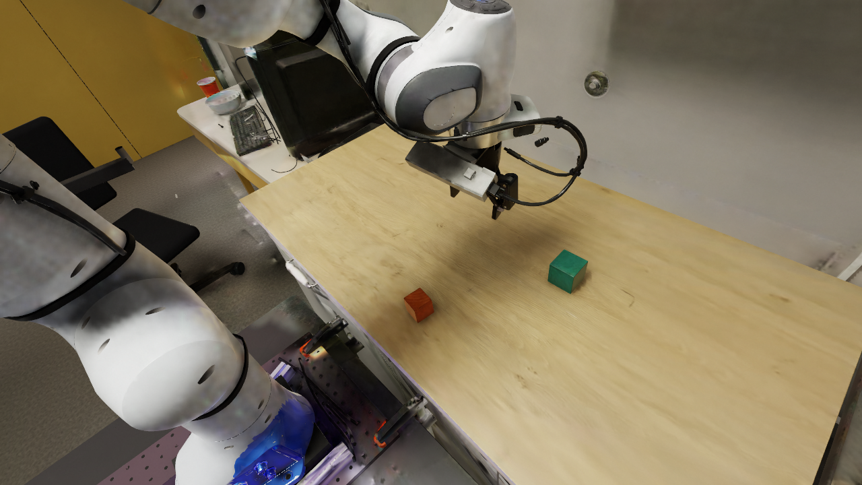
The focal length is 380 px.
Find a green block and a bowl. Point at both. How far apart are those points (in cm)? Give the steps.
Green block: pixel (566, 269), depth: about 68.9 cm
Bowl: pixel (222, 101), depth: about 202.0 cm
Offset in the image plane: about 158.6 cm
Depth offset = 202.0 - 68.9 = 133.1 cm
Straight-line distance = sqrt(offset in the image plane^2 + depth offset^2) = sqrt(158.6^2 + 133.1^2) = 207.0 cm
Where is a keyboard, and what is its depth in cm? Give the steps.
Pixel: (253, 143)
Opposite edges: (233, 137), (263, 125)
Size in pixels = sqrt((263 - 233)^2 + (137 - 125)^2) = 32 px
Actual size: about 14.5 cm
Depth = focal length * actual size / size in pixels = 380 * 14.5 / 32 = 172.2 cm
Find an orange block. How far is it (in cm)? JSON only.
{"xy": [421, 300], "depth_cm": 69.3}
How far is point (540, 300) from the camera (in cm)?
70.9
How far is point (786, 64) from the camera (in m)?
0.831
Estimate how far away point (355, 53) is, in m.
0.464
